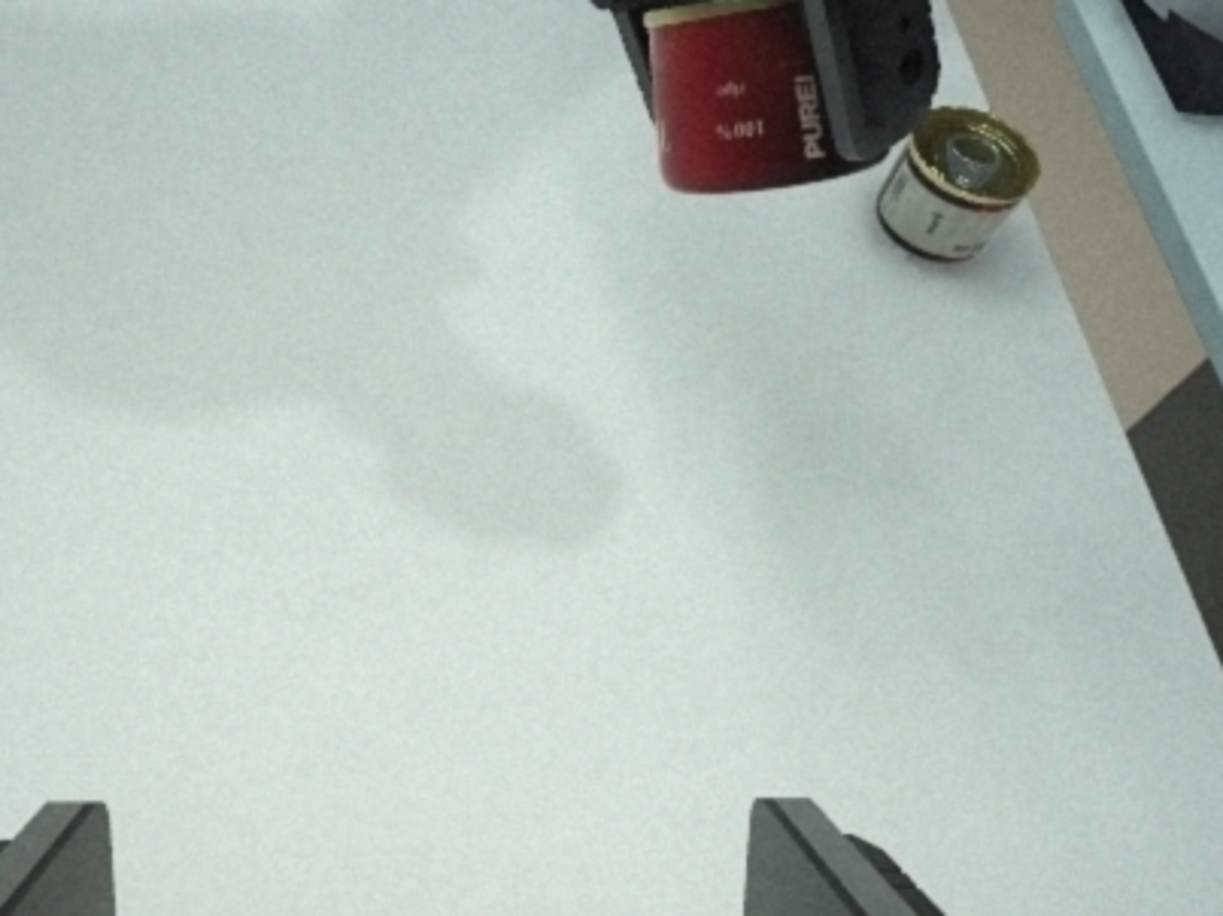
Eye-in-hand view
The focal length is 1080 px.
Q1. Would a 10 cm slot accommodate the food can at pixel (933, 201) widthwise? Return a boolean.
A1. true

Q2. What's the camera depth reading for the food can at pixel (933, 201)?
A2. 42.6 cm

